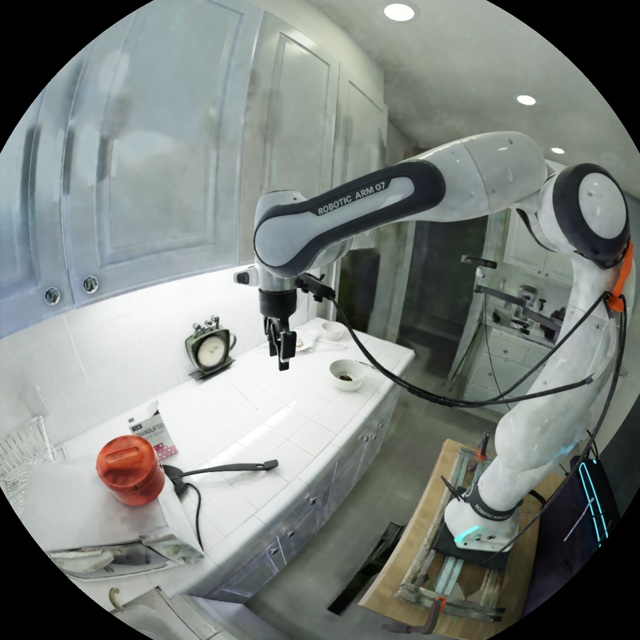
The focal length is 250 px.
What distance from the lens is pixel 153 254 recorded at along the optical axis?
0.39 m

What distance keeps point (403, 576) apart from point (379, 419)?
0.76m

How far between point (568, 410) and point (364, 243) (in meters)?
1.01

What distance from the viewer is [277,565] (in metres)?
0.66

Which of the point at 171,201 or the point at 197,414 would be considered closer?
the point at 171,201

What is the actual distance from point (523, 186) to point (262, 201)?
15.38 inches

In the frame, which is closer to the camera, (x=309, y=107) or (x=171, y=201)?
(x=171, y=201)

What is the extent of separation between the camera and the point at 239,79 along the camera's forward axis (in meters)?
0.36

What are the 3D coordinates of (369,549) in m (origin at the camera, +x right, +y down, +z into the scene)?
(0.278, 1.281, 0.950)

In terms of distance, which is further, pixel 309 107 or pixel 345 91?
pixel 345 91

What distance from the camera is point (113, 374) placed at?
0.60 m

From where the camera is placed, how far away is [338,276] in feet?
5.00

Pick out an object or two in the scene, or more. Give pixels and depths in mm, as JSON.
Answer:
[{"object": "toaster oven", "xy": [167, 524], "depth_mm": 244}, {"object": "red container", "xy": [129, 475], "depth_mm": 257}, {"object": "black kitchen utensil", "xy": [175, 473], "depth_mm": 499}, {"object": "cabinet door", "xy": [360, 138], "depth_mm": 806}]

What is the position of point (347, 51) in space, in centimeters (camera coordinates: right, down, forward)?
(11.1, -109.4, 57.9)

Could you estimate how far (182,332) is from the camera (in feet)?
2.64

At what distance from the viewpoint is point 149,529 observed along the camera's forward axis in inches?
8.81

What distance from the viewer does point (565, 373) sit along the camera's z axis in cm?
21.2

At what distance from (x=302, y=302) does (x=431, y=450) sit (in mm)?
1503
